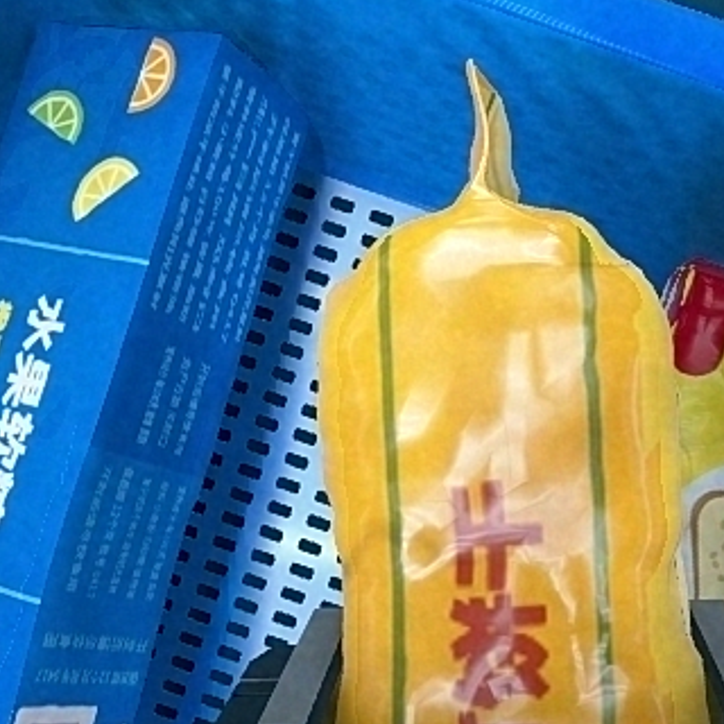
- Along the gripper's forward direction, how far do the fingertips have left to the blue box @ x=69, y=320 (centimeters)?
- around 12.8 cm
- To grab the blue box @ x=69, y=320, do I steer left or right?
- left
